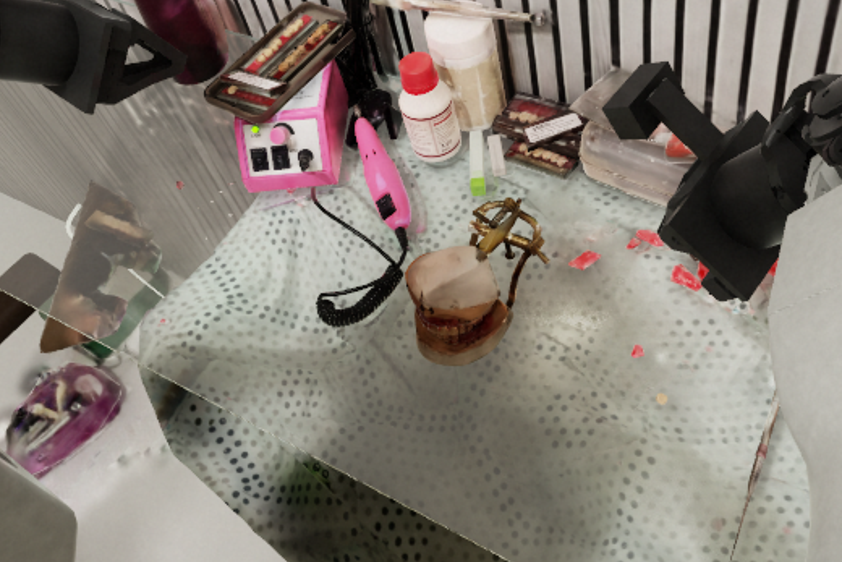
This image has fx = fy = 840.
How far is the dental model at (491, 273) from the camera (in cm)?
61.5
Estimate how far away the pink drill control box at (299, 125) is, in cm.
78.0
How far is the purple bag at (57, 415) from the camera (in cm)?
153.4
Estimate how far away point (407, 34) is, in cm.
80.2
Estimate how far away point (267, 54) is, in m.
0.78
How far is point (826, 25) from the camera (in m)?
0.57
